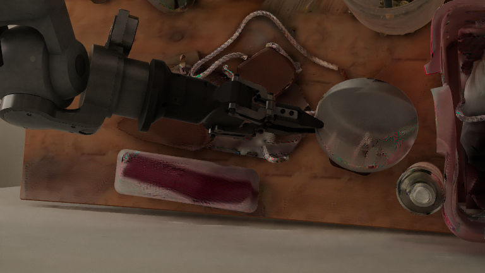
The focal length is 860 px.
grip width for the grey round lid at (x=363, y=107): 105 mm
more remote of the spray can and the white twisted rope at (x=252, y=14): the white twisted rope
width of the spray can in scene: 49 mm
